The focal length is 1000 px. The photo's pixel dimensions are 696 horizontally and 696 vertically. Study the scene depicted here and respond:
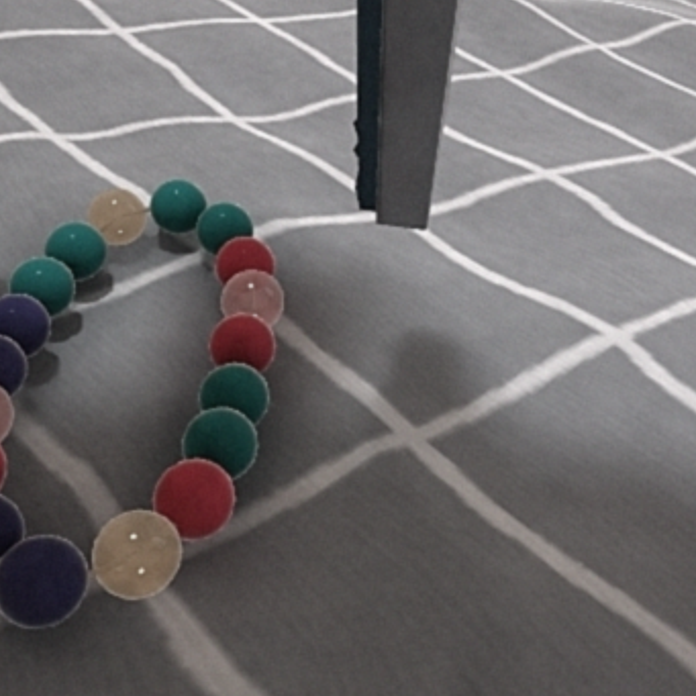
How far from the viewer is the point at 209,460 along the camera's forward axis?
0.117 m

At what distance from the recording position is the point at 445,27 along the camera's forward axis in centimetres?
8.9

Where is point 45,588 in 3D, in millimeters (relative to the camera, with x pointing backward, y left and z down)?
(-99, 28, 23)

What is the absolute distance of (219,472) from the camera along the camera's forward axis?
0.112m

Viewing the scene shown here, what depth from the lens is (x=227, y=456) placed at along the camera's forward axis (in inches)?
4.62

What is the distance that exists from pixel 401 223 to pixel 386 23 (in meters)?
0.027

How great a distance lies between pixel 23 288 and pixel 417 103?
0.227ft

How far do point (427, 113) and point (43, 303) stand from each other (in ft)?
0.224

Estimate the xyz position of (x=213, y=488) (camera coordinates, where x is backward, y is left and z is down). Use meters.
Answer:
(-0.110, 0.014, 0.015)

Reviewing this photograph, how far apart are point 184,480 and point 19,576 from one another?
1.9 cm

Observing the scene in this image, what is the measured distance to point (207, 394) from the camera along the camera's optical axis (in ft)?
0.412

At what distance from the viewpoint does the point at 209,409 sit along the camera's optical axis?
12.6 centimetres

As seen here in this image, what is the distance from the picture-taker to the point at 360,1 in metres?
0.089

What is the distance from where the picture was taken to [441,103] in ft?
0.317

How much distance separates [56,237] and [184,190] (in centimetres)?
2.1

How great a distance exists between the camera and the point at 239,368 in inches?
4.99

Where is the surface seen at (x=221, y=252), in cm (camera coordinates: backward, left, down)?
(-14.8, 1.8, -1.4)
